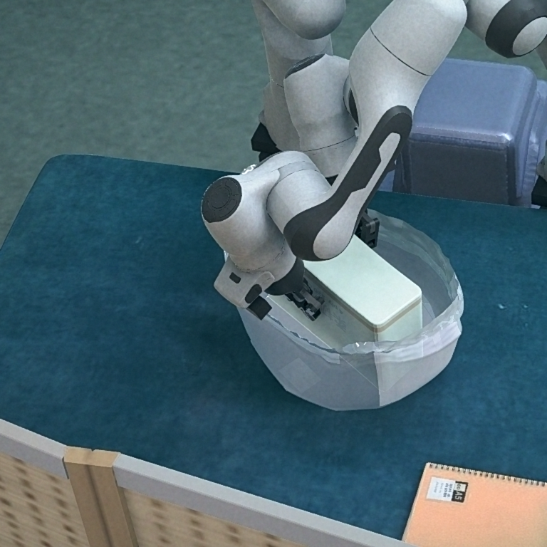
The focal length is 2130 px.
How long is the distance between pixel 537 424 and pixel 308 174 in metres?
0.542

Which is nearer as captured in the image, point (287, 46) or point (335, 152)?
point (335, 152)

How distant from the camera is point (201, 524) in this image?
1.972 m

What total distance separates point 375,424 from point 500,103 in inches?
27.39

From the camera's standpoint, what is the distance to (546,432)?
10.503ft

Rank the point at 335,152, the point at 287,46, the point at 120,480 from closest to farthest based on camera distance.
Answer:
1. the point at 120,480
2. the point at 335,152
3. the point at 287,46

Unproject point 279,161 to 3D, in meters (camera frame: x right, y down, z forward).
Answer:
(0.009, -0.160, 3.041)

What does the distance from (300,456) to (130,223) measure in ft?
1.932

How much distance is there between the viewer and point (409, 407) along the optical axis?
326.3cm

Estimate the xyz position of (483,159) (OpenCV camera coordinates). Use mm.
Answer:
(357, -194, 3630)

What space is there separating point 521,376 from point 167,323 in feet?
1.898

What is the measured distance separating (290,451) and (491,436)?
304 mm

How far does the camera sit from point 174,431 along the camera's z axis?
3.284 metres

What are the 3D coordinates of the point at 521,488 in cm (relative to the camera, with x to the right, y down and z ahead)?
(36.3, 31.5, 312.4)

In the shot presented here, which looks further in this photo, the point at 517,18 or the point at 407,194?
the point at 407,194

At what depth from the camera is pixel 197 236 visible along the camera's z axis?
3558 mm

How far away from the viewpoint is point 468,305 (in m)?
3.388

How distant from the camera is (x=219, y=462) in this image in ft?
10.607

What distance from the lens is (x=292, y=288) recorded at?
315.6cm

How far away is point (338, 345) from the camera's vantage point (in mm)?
3292

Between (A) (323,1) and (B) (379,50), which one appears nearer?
(B) (379,50)

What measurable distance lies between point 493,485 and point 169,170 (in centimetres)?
88.5

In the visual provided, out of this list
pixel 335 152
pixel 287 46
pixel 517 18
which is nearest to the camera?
pixel 517 18
